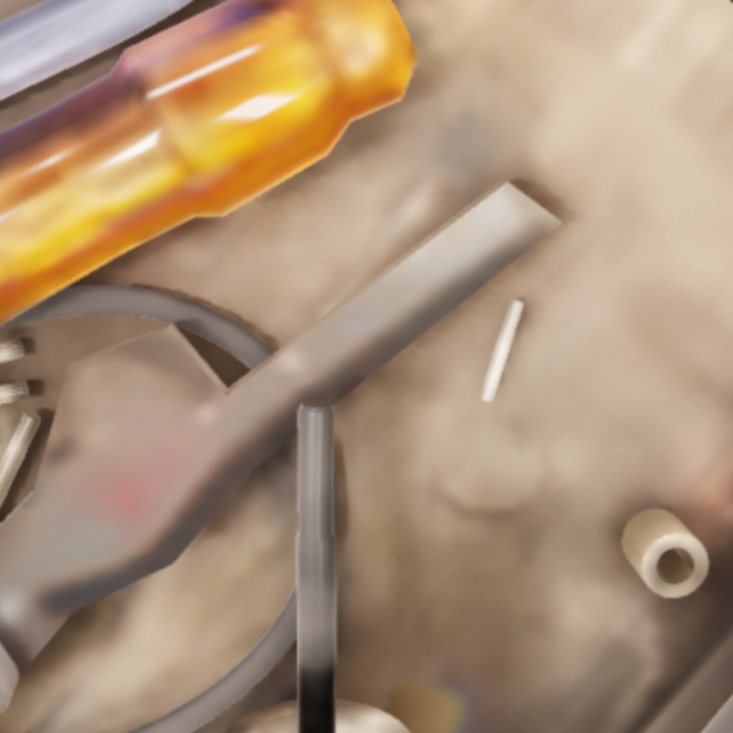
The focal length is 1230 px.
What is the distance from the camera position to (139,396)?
210mm

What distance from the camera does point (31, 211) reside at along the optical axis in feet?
0.62

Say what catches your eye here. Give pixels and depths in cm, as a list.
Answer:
- orange handled screwdriver [257,64]: 18.4 cm

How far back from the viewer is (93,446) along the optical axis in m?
0.21

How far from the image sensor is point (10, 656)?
213 millimetres

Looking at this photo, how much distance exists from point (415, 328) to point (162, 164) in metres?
0.05

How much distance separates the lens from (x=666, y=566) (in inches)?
8.89

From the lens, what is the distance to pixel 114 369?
20.9 centimetres

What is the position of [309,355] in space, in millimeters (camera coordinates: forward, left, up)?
(211, 10, 2)

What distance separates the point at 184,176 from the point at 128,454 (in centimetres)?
5.1

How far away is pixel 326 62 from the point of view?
0.612 ft

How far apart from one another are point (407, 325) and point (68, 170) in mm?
63

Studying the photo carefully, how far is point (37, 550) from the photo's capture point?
211 millimetres

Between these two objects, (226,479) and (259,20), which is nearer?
(259,20)

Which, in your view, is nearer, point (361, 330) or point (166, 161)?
point (166, 161)

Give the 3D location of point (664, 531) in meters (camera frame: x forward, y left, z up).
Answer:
(0.218, -0.053, -0.029)
